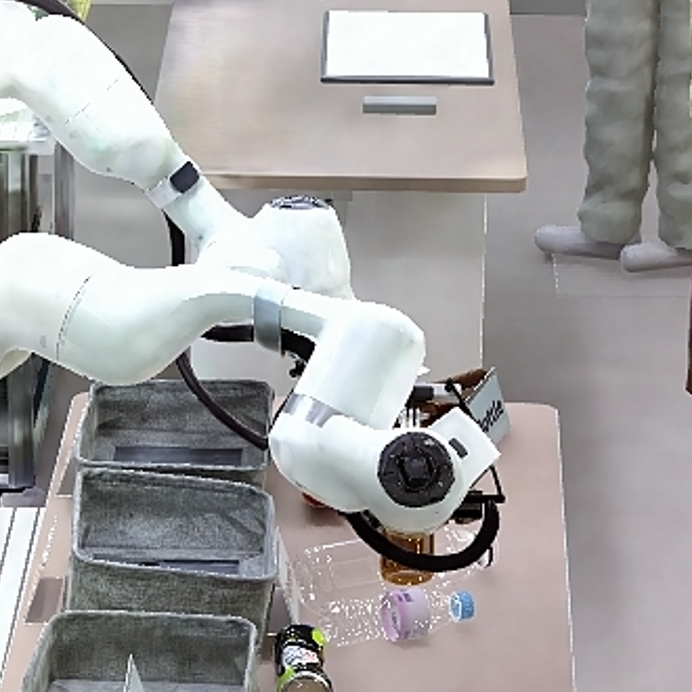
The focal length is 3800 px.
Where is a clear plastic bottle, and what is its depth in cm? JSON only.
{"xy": [399, 623], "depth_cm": 406.1}
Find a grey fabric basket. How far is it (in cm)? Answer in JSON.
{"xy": [183, 682], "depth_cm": 396.3}
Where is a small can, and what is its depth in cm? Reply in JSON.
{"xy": [296, 649], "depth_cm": 395.4}
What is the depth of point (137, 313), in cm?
349.0
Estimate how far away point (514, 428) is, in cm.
464.9
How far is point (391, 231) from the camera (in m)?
6.134
